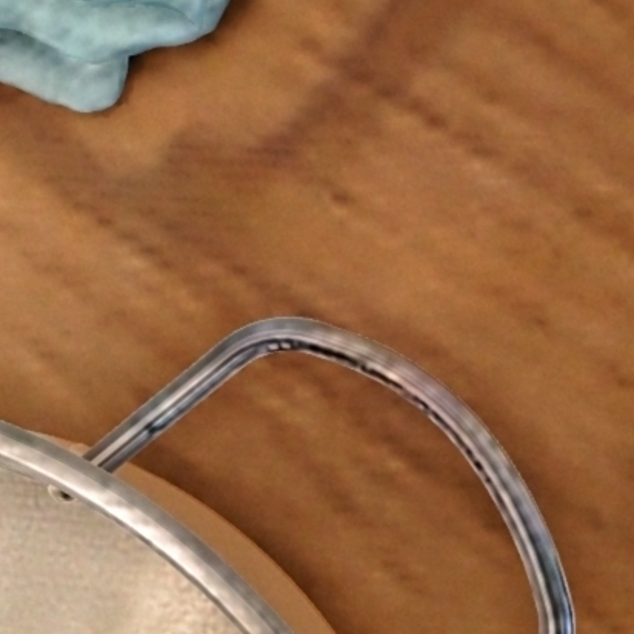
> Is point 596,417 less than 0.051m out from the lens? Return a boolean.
False
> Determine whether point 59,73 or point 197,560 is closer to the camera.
Point 197,560 is closest.
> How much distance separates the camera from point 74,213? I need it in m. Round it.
About 0.12m from the camera.
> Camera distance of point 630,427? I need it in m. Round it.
I'd estimate 0.11m.
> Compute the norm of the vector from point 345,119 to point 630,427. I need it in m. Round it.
approx 0.04m
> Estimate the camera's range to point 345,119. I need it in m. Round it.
0.12m, roughly.
